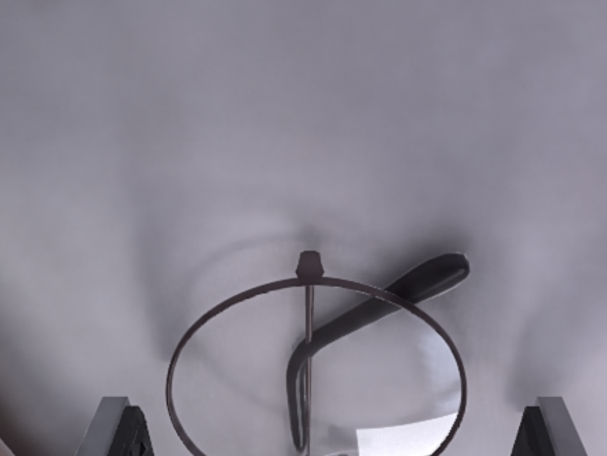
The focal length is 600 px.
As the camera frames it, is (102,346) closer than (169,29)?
No

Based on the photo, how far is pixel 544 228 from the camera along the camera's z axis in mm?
88

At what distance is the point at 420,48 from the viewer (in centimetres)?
7.5

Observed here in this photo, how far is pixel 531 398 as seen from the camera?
0.112 m

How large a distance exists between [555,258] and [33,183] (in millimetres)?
85

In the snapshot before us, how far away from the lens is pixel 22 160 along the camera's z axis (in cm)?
9.8

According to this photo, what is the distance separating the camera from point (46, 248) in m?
0.109

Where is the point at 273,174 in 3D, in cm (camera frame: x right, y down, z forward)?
(-0.5, -0.8, 9.1)

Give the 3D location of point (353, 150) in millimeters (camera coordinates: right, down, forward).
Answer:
(7, -11, 86)

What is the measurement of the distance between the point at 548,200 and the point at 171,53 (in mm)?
57

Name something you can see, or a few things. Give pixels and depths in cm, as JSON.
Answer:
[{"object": "round glasses", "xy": [282, 372], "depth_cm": 10.1}]

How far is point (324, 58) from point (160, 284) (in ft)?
0.176

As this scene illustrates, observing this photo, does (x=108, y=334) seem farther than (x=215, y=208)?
Yes

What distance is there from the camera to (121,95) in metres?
0.087

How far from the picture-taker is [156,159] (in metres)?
0.093

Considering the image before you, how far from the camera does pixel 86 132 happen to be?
92mm

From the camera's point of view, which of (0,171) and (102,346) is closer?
(0,171)

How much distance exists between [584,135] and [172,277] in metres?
0.071
